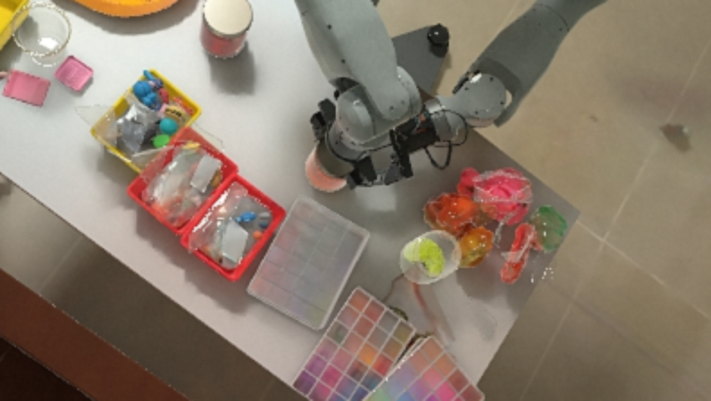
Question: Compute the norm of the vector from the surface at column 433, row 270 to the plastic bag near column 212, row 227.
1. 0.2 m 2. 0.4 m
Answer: 2

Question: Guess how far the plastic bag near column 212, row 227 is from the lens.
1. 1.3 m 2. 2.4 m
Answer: 1

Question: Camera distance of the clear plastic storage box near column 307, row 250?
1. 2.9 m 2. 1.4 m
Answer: 2

